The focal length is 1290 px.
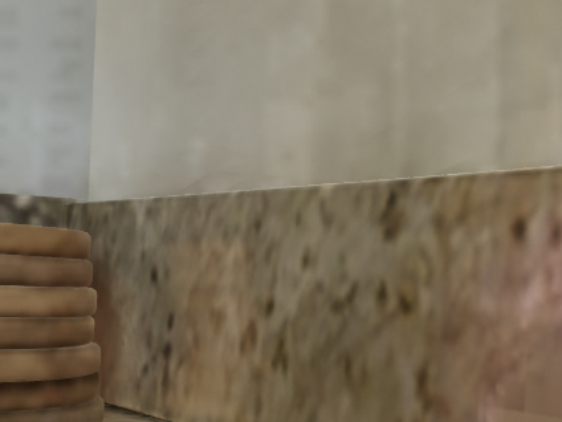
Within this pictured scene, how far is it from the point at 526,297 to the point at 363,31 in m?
0.154

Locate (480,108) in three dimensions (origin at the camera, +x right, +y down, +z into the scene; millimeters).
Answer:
(63, -32, 419)

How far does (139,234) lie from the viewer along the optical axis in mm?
590

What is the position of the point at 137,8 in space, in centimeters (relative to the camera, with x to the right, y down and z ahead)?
(-7.3, -10.2, 66.5)

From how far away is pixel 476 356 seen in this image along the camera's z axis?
379mm

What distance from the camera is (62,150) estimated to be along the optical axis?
70.0cm

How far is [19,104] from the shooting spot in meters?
0.688

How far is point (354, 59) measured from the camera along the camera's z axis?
1.592 feet

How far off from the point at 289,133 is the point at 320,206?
0.071 metres

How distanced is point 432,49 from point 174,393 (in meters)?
0.196

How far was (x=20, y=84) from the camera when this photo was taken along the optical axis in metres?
0.689

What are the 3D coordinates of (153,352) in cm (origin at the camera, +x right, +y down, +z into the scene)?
(-5.7, 6.3, 57.2)

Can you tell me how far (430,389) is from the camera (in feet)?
1.304

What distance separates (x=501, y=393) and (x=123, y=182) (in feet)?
1.106

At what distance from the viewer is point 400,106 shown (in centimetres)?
45.7

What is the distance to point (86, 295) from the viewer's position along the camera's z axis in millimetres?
513
